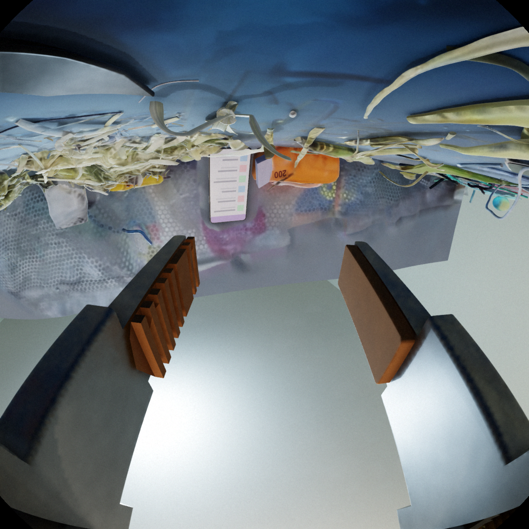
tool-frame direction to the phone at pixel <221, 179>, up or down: Down
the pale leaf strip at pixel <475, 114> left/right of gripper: Right
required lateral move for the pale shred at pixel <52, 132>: Left
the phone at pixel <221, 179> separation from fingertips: 0.406 m
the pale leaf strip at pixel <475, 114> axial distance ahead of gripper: 0.036 m
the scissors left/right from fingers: Left 0.066 m
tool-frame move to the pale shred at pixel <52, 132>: Left 0.134 m, then up 0.060 m, then forward 0.057 m
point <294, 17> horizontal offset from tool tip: Right 0.007 m
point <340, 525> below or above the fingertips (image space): Below
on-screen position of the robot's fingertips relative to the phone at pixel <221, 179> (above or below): Below
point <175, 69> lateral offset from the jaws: Left 0.041 m
